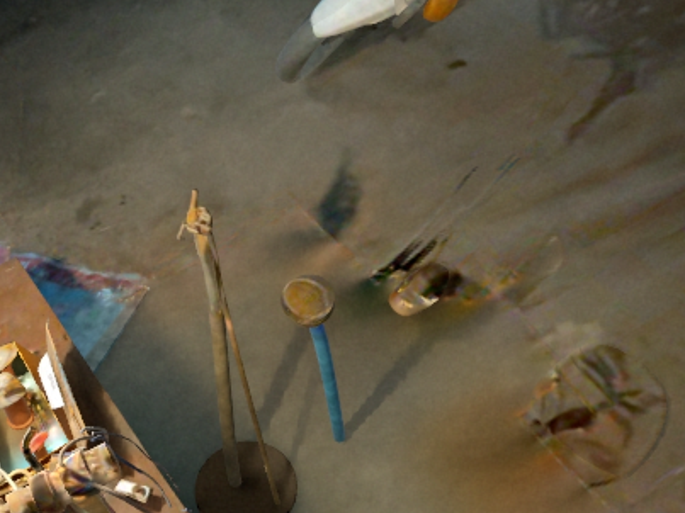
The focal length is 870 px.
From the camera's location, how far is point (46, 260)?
2359 mm

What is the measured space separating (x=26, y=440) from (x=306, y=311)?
744mm

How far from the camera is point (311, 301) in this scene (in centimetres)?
151.5

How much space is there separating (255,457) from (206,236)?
738mm

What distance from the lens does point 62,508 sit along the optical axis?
0.817 meters

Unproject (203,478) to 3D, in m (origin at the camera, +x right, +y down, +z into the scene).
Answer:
(-0.317, 0.501, 1.949)

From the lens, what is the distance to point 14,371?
1.185m

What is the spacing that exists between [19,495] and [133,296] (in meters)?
1.507

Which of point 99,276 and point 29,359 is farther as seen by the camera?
point 99,276

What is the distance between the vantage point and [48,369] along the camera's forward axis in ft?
3.553

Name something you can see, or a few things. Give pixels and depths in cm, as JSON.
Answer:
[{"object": "brown metal stand", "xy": [267, 493], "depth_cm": 192.7}, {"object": "small round yellow-brown cap", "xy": [313, 294], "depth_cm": 152.1}]

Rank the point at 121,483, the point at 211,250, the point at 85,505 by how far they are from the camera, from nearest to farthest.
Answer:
the point at 85,505 < the point at 121,483 < the point at 211,250

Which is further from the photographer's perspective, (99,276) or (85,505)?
(99,276)

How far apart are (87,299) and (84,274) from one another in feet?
0.308

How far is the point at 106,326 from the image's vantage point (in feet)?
7.279

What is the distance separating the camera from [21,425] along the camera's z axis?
114.3 centimetres

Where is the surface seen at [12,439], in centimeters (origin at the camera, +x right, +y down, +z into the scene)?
(-44.0, 24.4, 113.5)

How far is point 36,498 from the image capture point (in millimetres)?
805
